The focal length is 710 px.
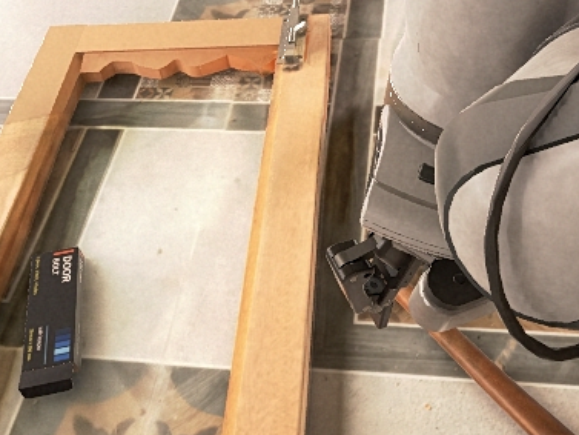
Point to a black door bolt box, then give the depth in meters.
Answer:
(48, 314), 0.689 meters

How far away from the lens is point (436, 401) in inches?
24.00

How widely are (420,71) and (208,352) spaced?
0.40m

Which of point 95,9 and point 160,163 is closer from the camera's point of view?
point 160,163

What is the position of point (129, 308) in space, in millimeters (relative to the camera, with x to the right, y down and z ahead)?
(-157, 89, 706)

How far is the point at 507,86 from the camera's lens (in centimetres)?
24.2

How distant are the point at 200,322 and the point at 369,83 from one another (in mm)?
372

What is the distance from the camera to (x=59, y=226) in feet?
2.57

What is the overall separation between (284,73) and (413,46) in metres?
0.53

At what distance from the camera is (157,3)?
3.377 ft

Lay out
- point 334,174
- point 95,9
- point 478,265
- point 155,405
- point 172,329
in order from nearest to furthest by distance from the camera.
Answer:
1. point 478,265
2. point 155,405
3. point 172,329
4. point 334,174
5. point 95,9

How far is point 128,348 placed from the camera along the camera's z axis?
2.226ft

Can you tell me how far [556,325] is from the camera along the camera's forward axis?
24.8cm

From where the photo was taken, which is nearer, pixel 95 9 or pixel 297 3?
pixel 297 3

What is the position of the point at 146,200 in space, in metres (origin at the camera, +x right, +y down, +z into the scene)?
(-0.158, -0.019, 0.792)

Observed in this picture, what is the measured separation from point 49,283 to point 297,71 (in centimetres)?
37.3

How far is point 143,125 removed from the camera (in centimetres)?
87.0

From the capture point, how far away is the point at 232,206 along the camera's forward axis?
773mm
